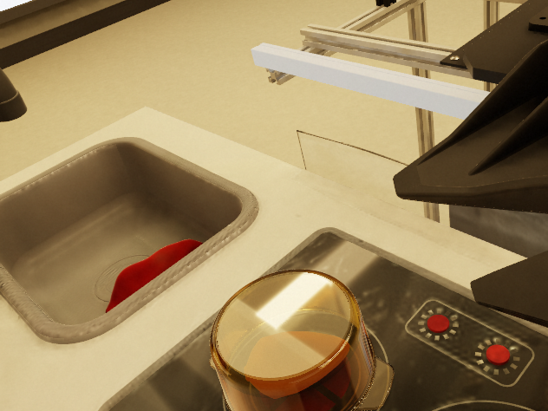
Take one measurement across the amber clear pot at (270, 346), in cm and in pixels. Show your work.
Real size ≈ 7.5 cm
Edge pixels: (221, 384), (364, 324)
Apparent size = sqrt((364 - 221)^2 + (384 - 324)^2) = 155 px
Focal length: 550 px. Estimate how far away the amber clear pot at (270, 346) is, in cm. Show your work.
Distance from the camera = focal length * real size / apparent size = 550 * 7.5 / 155 = 26.6 cm
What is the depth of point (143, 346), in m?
0.341
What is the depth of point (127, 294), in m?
0.456
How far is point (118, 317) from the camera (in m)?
0.359
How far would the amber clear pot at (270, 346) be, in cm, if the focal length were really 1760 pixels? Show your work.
Distance from the camera = focal length * real size / apparent size = 1760 * 7.5 / 155 = 85.2 cm
